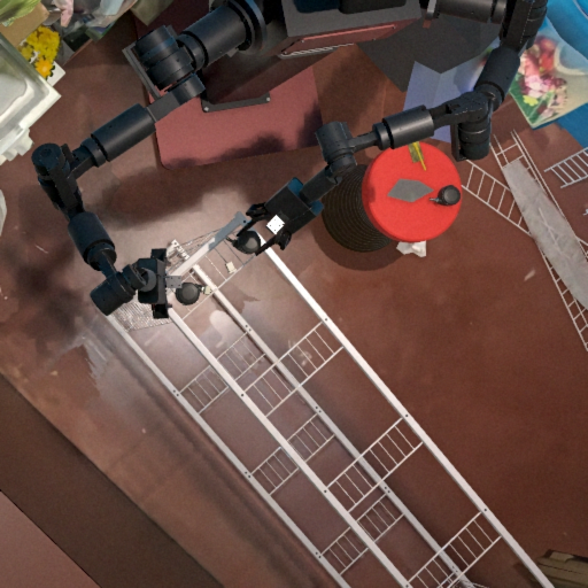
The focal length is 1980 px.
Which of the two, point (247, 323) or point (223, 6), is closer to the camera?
point (223, 6)

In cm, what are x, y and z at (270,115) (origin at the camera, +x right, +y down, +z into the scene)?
(-6.5, -49.1, 544.3)

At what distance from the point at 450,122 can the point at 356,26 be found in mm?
303

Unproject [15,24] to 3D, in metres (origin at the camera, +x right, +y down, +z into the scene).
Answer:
(-0.679, -0.657, 4.828)

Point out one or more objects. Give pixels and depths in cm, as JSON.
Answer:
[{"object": "long white cover", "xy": [554, 224], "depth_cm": 565.1}, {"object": "black caster wheel", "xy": [190, 289], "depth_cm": 449.5}]

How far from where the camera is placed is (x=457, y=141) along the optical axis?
433.6 cm

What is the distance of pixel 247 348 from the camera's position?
5406 mm

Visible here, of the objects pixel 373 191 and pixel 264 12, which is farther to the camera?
pixel 373 191

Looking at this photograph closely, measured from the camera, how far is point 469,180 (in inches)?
221.03

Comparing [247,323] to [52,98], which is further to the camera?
[247,323]

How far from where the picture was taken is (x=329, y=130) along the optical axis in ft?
13.870

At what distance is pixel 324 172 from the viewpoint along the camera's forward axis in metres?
4.250

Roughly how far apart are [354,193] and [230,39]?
1.092m

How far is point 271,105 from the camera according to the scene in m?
5.445

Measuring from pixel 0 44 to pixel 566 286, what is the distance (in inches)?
78.37

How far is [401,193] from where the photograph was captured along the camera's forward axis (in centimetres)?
508.0

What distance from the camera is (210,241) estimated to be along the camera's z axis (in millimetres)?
4547

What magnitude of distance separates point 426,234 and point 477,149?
2.536 ft
